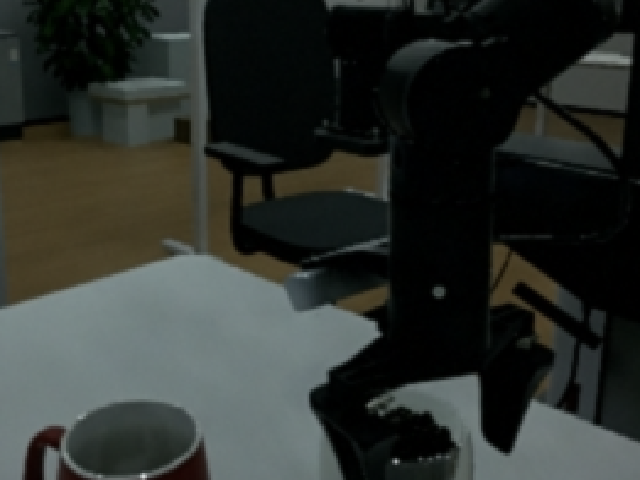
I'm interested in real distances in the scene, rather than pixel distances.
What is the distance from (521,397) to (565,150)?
53.1 centimetres

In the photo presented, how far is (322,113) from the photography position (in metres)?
2.254

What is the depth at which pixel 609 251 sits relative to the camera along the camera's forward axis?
0.858 metres

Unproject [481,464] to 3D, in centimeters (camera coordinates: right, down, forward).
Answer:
(12.0, 16.3, 58.9)

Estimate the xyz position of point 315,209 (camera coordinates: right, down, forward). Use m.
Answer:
(-0.017, -0.099, 2.131)

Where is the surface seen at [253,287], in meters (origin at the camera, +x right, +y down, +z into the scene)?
(-0.080, 0.051, 0.893)

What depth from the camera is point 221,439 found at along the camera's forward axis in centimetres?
60.5

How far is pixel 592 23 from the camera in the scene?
14.65 inches

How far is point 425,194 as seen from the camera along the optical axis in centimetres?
38.7

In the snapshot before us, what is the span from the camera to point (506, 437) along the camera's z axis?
0.490m

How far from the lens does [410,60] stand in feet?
1.247

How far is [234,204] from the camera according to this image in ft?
6.142

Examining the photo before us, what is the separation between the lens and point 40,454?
479mm

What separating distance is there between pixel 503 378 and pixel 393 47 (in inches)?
19.08
